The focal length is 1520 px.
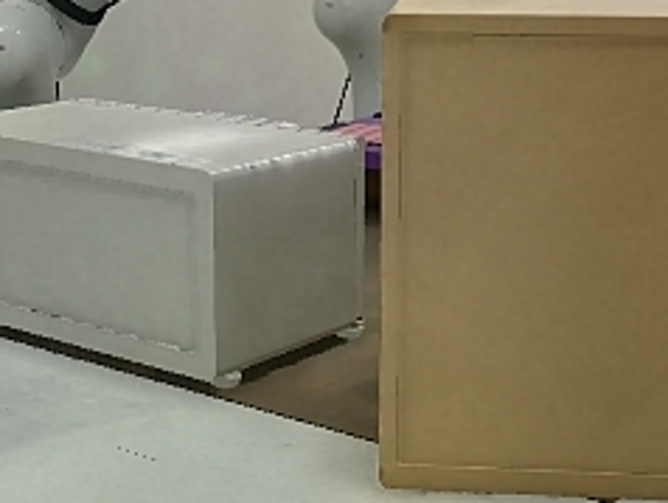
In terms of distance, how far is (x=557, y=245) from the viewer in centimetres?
100.7

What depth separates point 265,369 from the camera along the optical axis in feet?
4.301

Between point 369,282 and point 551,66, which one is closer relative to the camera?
point 551,66

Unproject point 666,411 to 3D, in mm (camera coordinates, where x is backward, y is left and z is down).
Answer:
(-1027, -224, 108)

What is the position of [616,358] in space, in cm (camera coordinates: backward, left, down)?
(-102.2, -18.9, 7.1)

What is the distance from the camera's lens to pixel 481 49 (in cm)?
98.1

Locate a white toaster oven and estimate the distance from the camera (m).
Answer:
[183, 282], 1.247 m

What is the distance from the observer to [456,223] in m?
1.011

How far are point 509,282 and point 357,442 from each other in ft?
0.682

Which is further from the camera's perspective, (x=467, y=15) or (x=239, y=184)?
(x=239, y=184)

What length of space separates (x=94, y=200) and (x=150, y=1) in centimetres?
137.8

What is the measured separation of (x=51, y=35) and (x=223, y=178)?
24.83 inches

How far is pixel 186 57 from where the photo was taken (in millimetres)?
2710

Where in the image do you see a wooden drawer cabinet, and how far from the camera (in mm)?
(649,254), 1002 mm

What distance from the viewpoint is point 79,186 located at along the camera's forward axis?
1302 millimetres

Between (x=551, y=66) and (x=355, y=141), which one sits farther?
(x=355, y=141)

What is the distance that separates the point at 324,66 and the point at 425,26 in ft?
6.826

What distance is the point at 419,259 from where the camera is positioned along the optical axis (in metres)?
1.020

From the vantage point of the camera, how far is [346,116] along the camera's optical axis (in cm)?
313.5
